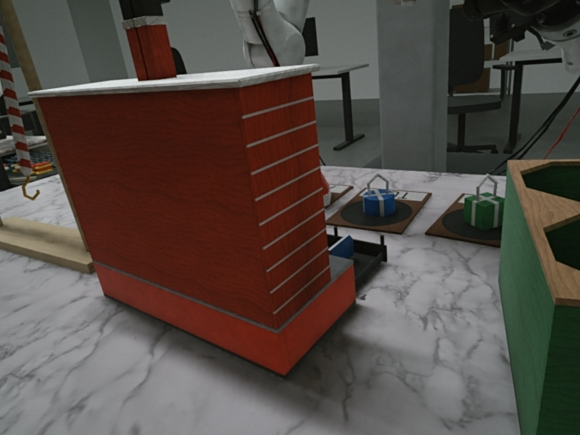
What depth does the camera see the white lid at pixel (150, 68) at, in cm?

34.2 cm.

How far back from the lens is the candy cane at pixel (21, 152), in cm?

60.6 cm.

What's the distance to the tom mat at pixel (353, 209) from the camera position, in cm?

63.6 cm.

What's the distance between the tom mat at pixel (353, 209) and the kim mat at pixel (489, 237), in cm?

20.4 cm.

What's the distance from my viewpoint to the blue present at pixel (375, 200), in cm?

58.9 cm.

Hey, which is nearer the camera, the kim mat at pixel (489, 237) or the spot at pixel (223, 362)?

The spot at pixel (223, 362).

depth of the green present at pixel (476, 206)
Measure in cm.

51.9 cm.

